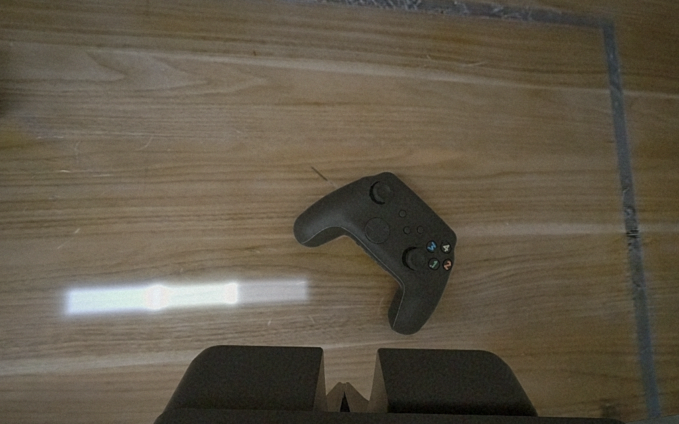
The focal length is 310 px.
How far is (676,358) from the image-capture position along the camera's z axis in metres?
0.374

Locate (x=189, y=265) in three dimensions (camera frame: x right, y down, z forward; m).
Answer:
(-0.137, 0.049, 0.287)

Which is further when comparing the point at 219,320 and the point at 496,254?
the point at 496,254

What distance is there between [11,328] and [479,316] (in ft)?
1.395

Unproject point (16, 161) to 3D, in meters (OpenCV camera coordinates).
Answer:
(-0.278, -0.043, 0.270)

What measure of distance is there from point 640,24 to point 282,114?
491 millimetres

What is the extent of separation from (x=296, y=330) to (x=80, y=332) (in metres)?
0.182

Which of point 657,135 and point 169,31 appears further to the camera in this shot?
point 657,135

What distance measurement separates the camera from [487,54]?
368 mm

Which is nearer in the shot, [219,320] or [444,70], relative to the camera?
[219,320]

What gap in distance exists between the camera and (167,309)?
0.280 m

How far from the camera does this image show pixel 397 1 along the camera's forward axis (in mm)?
353

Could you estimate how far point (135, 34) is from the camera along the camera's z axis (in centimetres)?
29.8

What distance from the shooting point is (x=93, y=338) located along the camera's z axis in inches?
10.53

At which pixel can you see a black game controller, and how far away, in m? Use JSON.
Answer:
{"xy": [417, 254], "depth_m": 0.269}

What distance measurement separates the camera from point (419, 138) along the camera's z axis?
34.1cm

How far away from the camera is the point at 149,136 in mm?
291

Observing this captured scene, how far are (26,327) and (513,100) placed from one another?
1.731 ft
